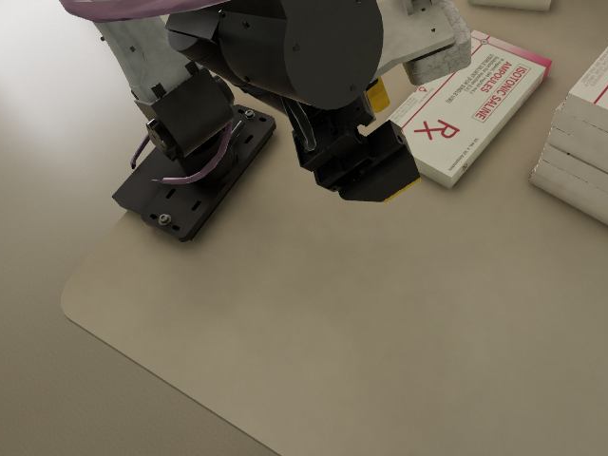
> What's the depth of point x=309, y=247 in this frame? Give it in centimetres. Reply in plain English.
Around 55 cm.
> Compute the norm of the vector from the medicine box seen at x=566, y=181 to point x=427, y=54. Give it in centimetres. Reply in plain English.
~29 cm
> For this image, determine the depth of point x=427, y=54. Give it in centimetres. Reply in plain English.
Maybe 30 cm.
